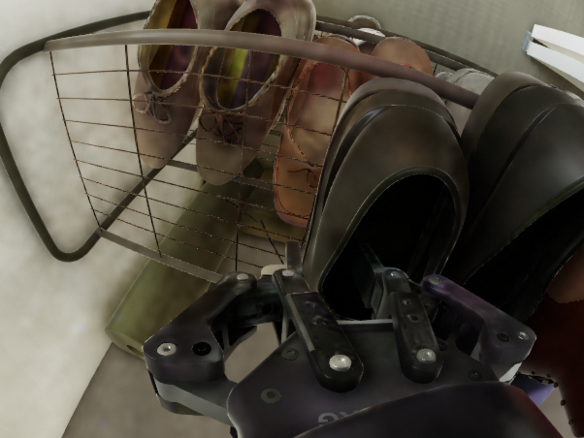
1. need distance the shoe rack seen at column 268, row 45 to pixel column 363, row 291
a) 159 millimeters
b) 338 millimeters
a
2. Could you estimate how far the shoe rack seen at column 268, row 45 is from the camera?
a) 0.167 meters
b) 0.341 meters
a
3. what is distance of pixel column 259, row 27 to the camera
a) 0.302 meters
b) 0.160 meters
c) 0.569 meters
a
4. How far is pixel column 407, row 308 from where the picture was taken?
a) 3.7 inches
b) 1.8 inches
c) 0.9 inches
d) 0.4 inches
a
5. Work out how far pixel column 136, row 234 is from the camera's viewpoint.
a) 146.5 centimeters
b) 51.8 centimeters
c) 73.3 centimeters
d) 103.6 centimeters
b
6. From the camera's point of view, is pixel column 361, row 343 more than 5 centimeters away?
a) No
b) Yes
b
